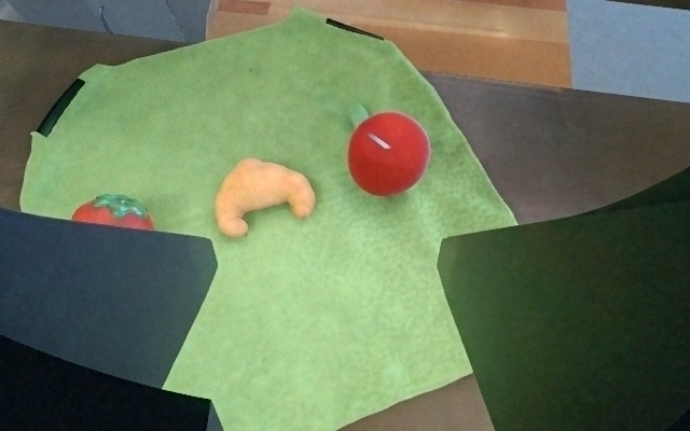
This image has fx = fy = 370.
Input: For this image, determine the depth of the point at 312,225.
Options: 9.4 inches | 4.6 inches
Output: 9.4 inches
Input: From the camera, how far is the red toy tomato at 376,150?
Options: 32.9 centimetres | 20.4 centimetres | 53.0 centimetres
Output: 20.4 centimetres
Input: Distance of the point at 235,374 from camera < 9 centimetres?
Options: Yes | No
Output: No
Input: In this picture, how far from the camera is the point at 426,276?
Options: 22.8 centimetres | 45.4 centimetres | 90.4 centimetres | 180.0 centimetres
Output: 22.8 centimetres
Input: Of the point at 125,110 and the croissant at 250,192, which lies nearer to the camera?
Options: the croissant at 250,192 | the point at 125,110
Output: the croissant at 250,192
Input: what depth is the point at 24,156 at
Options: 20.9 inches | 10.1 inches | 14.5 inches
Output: 10.1 inches
